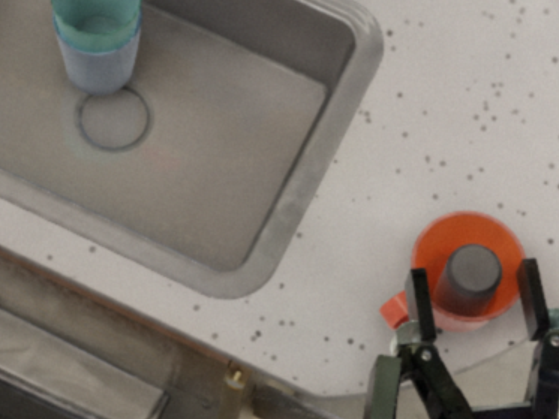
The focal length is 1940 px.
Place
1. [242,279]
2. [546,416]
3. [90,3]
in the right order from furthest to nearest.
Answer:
[90,3], [242,279], [546,416]

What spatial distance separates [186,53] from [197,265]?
16.7 cm

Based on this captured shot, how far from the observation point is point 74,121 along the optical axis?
1090mm

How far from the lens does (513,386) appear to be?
1568mm

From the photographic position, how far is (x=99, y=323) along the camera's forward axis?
1.029 m

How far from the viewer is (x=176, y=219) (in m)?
1.074

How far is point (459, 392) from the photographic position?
889mm

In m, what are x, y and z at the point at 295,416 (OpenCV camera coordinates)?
(0.009, 0.119, 1.111)

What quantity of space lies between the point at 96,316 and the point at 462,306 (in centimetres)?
19.6

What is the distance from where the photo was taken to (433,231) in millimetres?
972

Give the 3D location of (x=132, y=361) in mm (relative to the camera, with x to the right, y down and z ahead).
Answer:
(-81, 84, 1067)

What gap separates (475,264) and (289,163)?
179mm

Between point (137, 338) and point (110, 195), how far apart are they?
9.6 cm

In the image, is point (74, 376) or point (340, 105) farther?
point (74, 376)

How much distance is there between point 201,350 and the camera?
0.989 meters

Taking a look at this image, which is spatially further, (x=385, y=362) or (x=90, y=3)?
(x=90, y=3)

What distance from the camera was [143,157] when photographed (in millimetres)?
1086

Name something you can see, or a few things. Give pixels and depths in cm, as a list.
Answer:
- teal cup [102, 2]: 106.9 cm
